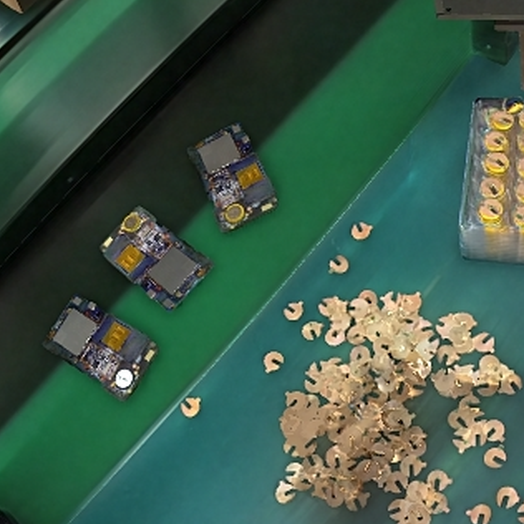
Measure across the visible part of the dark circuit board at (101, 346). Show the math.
Physical size ~ 6.9 cm
Edges: (84, 373), (120, 318)
Apparent size = sqrt((120 - 84)**2 + (373 - 318)**2) = 66 px
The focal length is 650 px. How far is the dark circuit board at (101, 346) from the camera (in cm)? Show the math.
Depth = focal length * physical size / apparent size = 650 * 6.9 / 66 = 68.0 cm
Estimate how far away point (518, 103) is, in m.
0.56
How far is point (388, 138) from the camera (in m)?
0.67
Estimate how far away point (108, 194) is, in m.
0.76
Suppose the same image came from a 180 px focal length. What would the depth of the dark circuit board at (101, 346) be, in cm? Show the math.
Depth = focal length * physical size / apparent size = 180 * 6.9 / 66 = 18.8 cm
